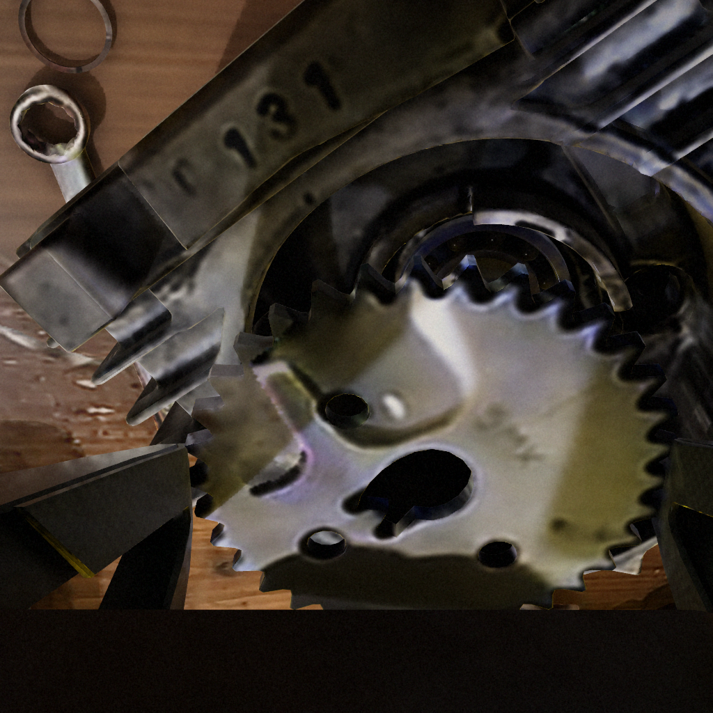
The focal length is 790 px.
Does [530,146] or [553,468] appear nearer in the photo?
[553,468]

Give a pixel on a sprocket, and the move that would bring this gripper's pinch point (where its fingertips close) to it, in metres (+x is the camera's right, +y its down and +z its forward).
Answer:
(565, 472), offset (0.020, -0.003, -0.004)

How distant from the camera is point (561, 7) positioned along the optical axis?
0.107 metres

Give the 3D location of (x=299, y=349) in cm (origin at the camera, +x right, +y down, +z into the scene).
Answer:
(-0.8, -0.1, 10.5)

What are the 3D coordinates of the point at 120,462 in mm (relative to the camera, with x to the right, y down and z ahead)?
(-27, 12, 90)

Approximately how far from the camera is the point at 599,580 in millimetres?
410

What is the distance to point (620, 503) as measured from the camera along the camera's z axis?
12.1 cm

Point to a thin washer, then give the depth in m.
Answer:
[98, 59], 0.219 m

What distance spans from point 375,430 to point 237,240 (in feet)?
0.124

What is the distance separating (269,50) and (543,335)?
0.051 metres

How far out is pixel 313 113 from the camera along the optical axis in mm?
105

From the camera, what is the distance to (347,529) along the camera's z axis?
124mm

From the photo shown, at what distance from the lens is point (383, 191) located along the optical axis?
0.146 metres

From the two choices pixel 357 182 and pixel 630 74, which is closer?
pixel 630 74

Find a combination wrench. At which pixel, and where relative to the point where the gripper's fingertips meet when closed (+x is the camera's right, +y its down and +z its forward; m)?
[68, 176], offset (-0.097, -0.075, 0.115)

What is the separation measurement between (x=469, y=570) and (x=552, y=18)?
0.277 feet

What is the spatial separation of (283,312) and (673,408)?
0.056 m

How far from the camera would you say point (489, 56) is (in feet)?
0.348

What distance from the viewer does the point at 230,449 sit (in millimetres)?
114
